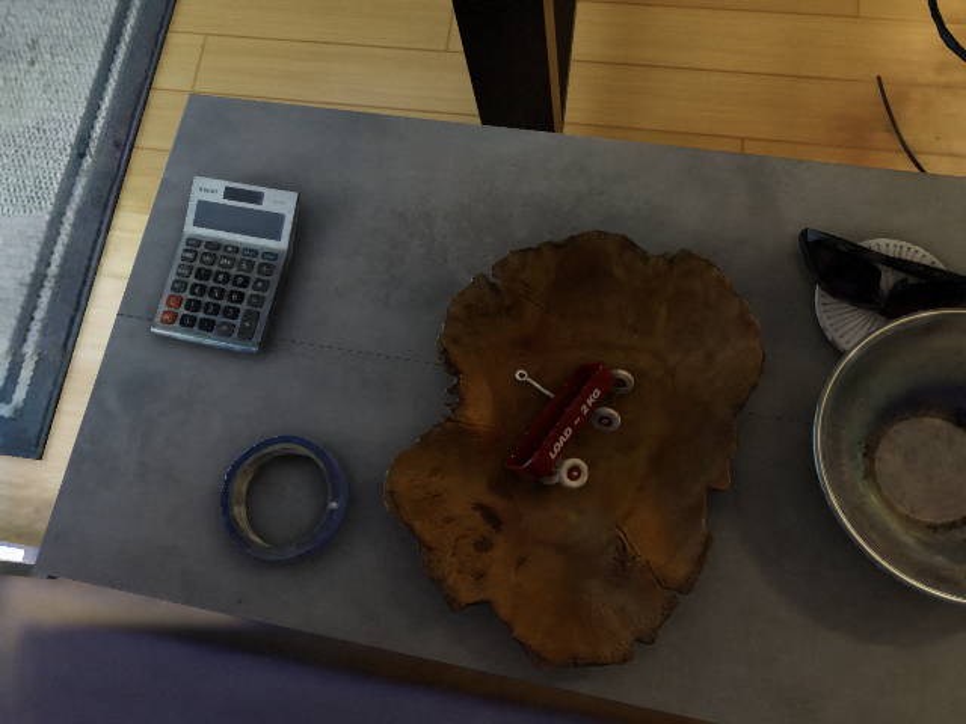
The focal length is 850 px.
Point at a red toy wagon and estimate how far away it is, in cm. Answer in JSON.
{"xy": [551, 423], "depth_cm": 63.8}
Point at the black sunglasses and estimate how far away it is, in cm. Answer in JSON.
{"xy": [820, 252], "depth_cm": 64.8}
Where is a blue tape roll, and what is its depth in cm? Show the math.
Location: (302, 447)
Opposite edges: (220, 498), (348, 498)
Size in pixels = 348 - 220 = 128 px
True size ~ 9.8 cm
Depth = focal length * true size / size in pixels = 850 * 9.8 / 128 = 65.1 cm
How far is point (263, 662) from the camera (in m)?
0.603
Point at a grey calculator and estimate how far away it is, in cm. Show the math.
Location: (228, 258)
Opposite edges: (206, 343), (252, 184)
Size in pixels = sqrt((252 - 206)**2 + (343 - 184)**2) = 166 px
True size ~ 14.2 cm
Depth = focal length * true size / size in pixels = 850 * 14.2 / 166 = 72.7 cm
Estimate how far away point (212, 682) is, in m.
0.460
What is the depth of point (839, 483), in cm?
60.4
